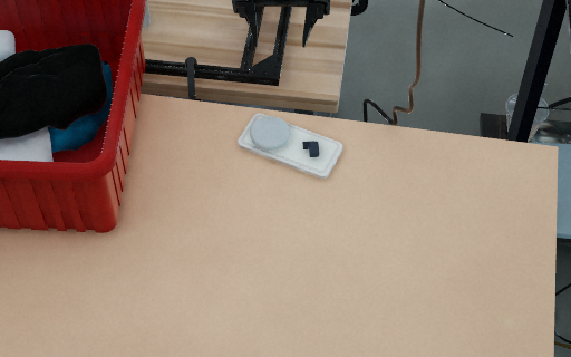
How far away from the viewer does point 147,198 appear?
1.814 m

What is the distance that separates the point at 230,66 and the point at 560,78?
4.571ft

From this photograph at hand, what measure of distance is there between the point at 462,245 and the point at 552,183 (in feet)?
0.704

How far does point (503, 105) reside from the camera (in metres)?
3.028

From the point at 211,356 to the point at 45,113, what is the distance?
0.515m

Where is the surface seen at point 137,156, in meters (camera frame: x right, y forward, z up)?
(-0.265, 1.868, 0.039)

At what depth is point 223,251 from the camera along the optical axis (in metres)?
1.748

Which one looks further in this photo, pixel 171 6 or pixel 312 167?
pixel 171 6

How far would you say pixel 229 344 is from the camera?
164.6 centimetres

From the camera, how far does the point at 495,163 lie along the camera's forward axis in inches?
72.97

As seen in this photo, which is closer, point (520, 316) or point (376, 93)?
point (520, 316)

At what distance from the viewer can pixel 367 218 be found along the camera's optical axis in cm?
178.6

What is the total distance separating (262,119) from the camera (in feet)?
6.188

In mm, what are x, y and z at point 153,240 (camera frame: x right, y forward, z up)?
(-224, 1762, -105)

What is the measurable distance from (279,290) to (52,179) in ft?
1.329

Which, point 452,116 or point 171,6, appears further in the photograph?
point 452,116

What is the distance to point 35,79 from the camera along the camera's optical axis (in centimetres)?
181.4
